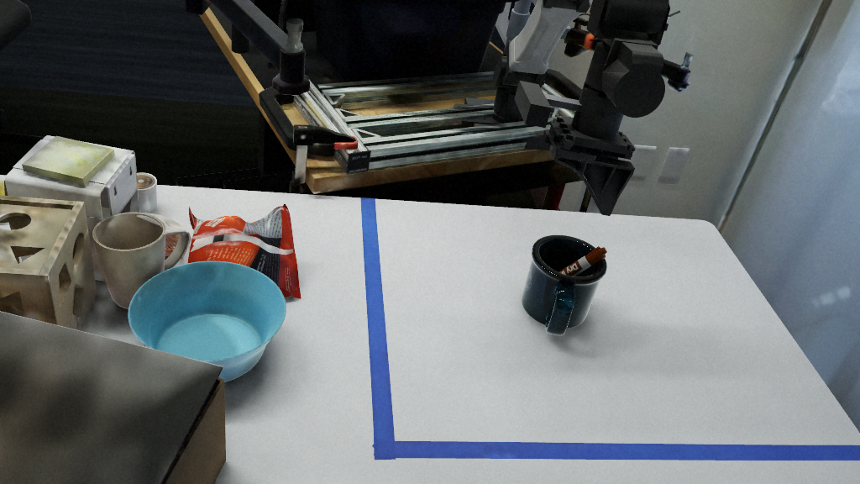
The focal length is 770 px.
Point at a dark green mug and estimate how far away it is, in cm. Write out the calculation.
Location: (548, 297)
Edge pixels: (541, 323), (578, 238)
Size in pixels = √((578 - 541)² + (323 - 238)²) = 93 px
Actual size ≈ 13.2 cm
Distance from the camera = focal length · actual size / size in pixels = 770 · 13.2 / 93 = 109.3 cm
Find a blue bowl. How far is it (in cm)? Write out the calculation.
Location: (200, 310)
Edge pixels: (145, 283), (270, 339)
Size in pixels = √((270 - 145)² + (339 - 283)²) = 137 px
Actual size ≈ 16.4 cm
Distance from the camera = focal length · actual size / size in pixels = 770 · 16.4 / 137 = 92.2 cm
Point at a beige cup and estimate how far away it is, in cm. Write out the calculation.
Location: (131, 253)
Edge pixels: (103, 275), (166, 216)
Size in pixels = √((166 - 103)² + (275 - 216)²) = 86 px
Actual size ≈ 10.5 cm
Distance from the camera = focal length · actual size / size in pixels = 770 · 10.5 / 86 = 94.0 cm
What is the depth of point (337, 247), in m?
1.141
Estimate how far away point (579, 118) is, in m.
0.929
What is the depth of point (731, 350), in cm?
108.4
